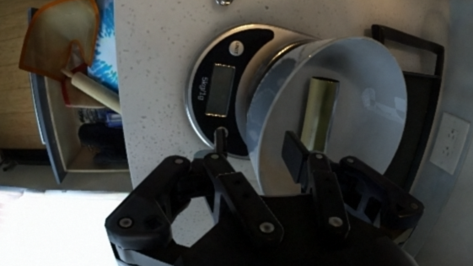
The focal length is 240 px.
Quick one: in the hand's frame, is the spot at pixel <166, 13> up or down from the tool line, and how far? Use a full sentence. In the gripper frame, the spot at pixel <166, 13>'s up/down displacement from the approach line is 10 cm up.
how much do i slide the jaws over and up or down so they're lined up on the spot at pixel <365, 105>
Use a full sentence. For a straight-on approach to the spot at pixel <365, 105>, shift the end effector 15 cm right and 0 cm up.
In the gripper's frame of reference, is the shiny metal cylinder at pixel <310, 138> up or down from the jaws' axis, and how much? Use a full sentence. The up/down move of the end effector in its own frame that lines it up with the shiny metal cylinder at pixel <310, 138> is 2 cm down.
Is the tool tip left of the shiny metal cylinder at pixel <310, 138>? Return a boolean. true
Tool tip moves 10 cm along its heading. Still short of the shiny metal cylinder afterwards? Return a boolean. false
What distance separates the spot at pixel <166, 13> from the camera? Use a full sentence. The camera depth at the spot at pixel <166, 13> is 23 cm.
